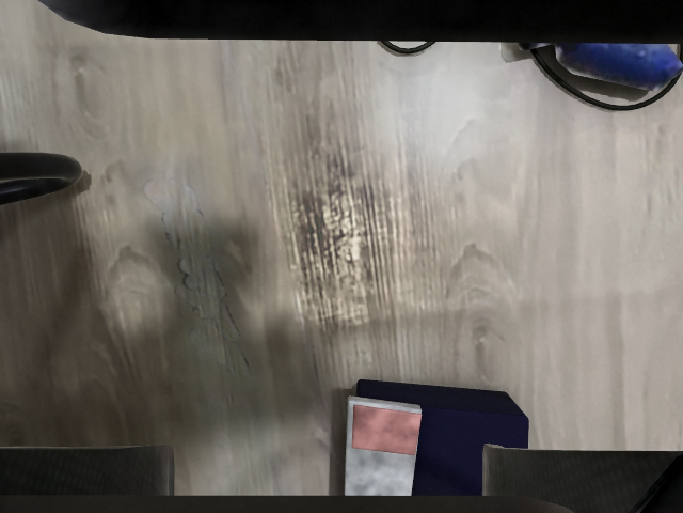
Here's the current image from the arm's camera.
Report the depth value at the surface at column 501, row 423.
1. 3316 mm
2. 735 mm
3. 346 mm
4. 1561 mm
3
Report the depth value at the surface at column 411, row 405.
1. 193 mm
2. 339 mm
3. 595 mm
2
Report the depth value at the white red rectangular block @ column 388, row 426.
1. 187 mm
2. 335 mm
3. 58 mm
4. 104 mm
2
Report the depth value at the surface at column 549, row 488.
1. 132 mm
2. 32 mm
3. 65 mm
3
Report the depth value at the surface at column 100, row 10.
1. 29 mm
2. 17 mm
2
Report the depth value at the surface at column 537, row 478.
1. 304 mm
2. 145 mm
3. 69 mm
3
